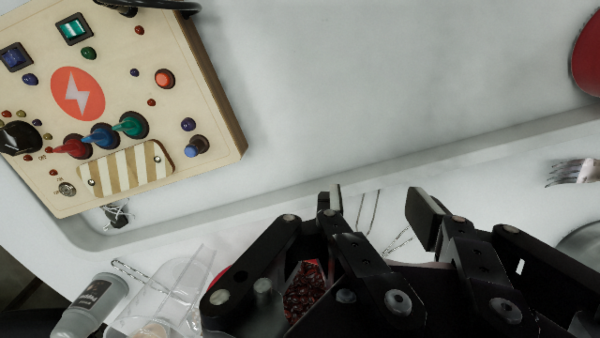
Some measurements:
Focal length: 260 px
In gripper coordinates, the vertical delta from the gripper's pointing axis to the grey shaker is 16.5 centimetres down.
Of the point at [348, 179] and the point at [182, 118], the fingers are closer to the point at [348, 179].
In the pointing direction, the distance still to close between the jaws and the grey shaker is 3.5 centimetres.
You point straight at the point at [584, 156] after moving 20.7 centimetres to the right and 0.5 centimetres up.
Aligning the TCP with the grey shaker requires a shift to the left.
The along-axis distance from the fingertips to the point at [584, 156] works out to 9.2 centimetres.
